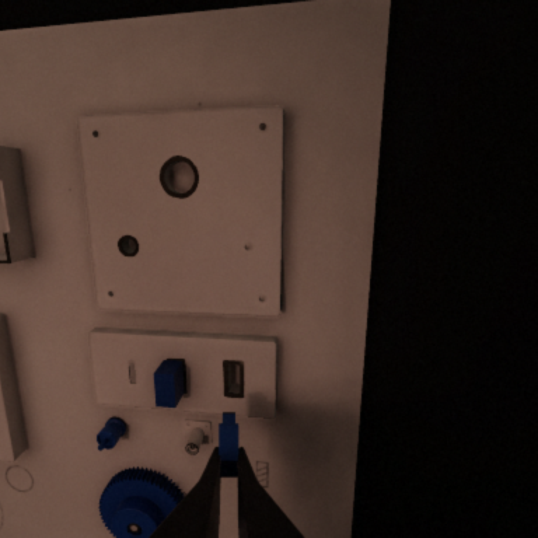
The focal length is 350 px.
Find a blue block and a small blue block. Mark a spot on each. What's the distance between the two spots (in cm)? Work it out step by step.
Blue block: at (168, 371), depth ≈ 19.8 cm
Small blue block: at (229, 443), depth ≈ 16.1 cm
Offset across the image ≈ 4.1 cm
Depth offset = 19.8 − 16.1 = 3.7 cm
Straight-line distance = √(offset across the image² + depth offset²) = √(4.1² + 3.7²) = 5.5 cm
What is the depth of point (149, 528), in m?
0.229
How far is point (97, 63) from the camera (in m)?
0.189
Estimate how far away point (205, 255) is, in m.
0.194
